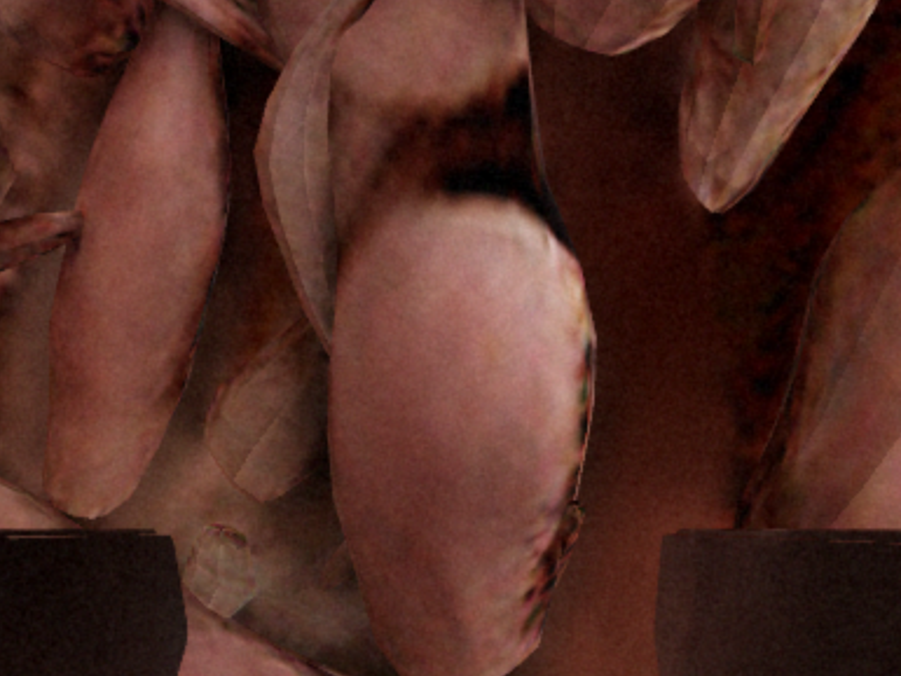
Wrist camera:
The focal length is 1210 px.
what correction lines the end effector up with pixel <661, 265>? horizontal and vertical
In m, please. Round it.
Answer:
right 0.02; up 0.01
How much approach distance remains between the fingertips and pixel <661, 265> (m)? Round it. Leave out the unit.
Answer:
0.03
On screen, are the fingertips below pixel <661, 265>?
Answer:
yes
